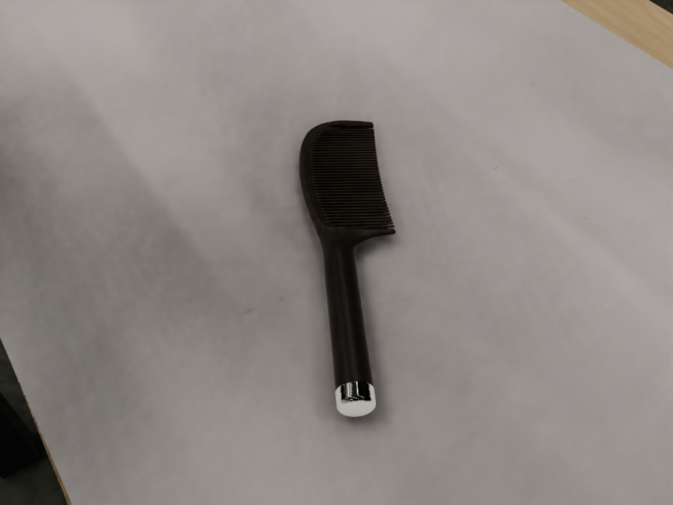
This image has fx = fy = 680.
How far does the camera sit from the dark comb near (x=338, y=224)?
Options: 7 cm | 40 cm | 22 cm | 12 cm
40 cm
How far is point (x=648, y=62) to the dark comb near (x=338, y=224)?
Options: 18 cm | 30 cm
30 cm
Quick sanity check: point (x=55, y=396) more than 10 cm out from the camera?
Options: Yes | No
Yes
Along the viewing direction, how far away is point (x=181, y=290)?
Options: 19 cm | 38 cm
38 cm
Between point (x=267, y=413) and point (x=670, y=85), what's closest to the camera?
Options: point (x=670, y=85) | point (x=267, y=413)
point (x=267, y=413)
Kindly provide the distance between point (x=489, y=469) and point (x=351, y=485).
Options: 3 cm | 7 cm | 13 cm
7 cm
